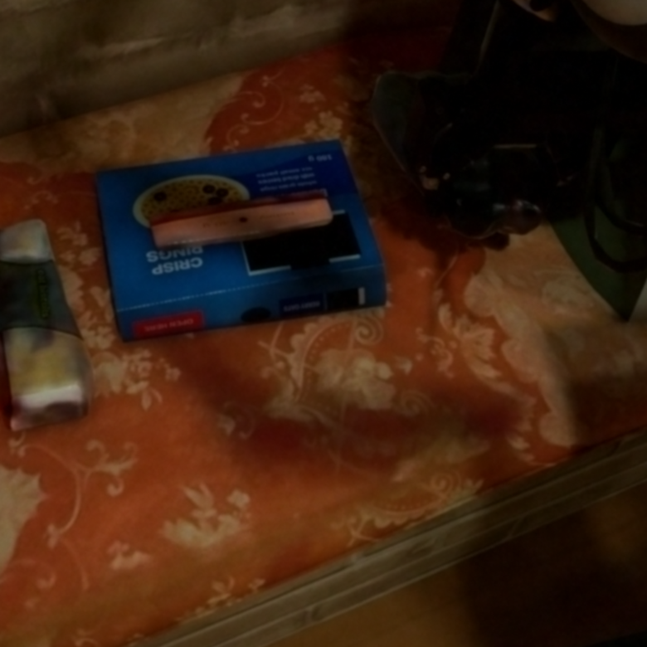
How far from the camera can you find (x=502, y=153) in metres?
0.66

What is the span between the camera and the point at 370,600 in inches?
37.94

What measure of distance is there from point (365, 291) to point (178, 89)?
0.929 feet

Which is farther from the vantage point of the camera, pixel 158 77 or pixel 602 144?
pixel 158 77

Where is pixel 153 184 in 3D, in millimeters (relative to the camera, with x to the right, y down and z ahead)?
(-130, -106, 687)

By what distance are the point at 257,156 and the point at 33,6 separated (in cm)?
20.8

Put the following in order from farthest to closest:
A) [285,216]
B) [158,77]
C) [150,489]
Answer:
[158,77] → [285,216] → [150,489]

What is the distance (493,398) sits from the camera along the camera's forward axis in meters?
0.64

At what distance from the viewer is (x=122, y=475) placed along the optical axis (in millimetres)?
577

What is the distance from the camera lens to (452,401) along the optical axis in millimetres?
631

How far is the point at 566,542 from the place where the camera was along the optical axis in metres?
1.02

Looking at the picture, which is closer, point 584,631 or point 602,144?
point 602,144

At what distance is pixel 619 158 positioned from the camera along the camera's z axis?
69.5cm

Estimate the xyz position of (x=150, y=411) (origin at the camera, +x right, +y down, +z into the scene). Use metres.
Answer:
(-0.117, 0.059, 0.607)

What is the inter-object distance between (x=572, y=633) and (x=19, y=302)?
0.69 meters

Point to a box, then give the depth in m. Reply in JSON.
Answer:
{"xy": [274, 289], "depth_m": 0.642}

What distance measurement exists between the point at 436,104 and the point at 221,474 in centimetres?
26.9

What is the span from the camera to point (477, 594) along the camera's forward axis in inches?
38.64
